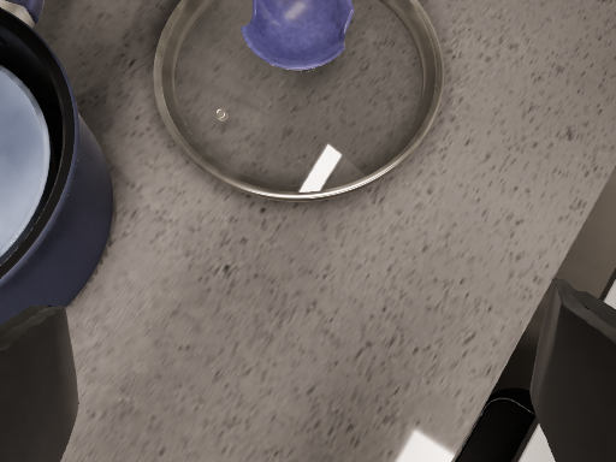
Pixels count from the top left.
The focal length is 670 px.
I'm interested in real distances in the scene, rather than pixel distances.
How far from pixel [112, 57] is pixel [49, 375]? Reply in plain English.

Just about 33.1 cm.

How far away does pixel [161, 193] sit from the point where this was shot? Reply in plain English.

37.7 cm.

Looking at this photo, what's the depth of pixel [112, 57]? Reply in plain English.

40.6 cm, roughly.

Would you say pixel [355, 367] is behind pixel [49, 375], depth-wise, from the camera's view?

yes

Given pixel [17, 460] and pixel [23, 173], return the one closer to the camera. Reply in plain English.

Looks like pixel [17, 460].

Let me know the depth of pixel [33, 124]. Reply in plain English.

I'd say 35.5 cm.

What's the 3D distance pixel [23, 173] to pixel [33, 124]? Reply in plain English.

About 3.1 cm.

